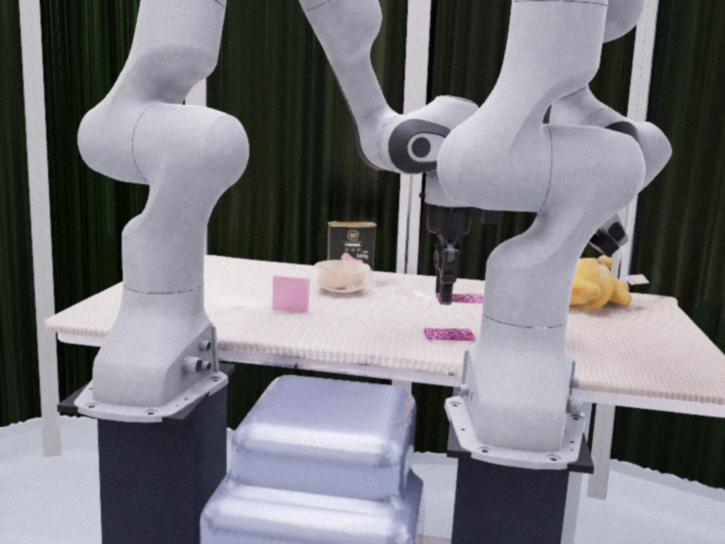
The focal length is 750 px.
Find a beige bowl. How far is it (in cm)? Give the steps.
Position in the image: (355, 277)
Edge pixels: (316, 277), (367, 277)
Size in the image = 367 - 316 = 51 px
Physical size ≈ 10.7 cm
Depth = focal length × physical size / size in the image = 750 × 10.7 / 51 = 157.4 cm
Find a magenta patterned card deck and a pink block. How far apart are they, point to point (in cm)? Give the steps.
Magenta patterned card deck: at (458, 333), depth ≈ 134.7 cm
Pink block: at (283, 296), depth ≈ 144.2 cm
Gap across the image ≈ 33.0 cm
Depth gap = 144.2 - 134.7 = 9.5 cm
Straight-line distance = √(gap across the image² + depth gap²) = √(33.0² + 9.5²) = 34.3 cm
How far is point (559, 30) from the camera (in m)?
0.846
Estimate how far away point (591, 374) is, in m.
1.189
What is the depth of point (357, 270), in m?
1.644
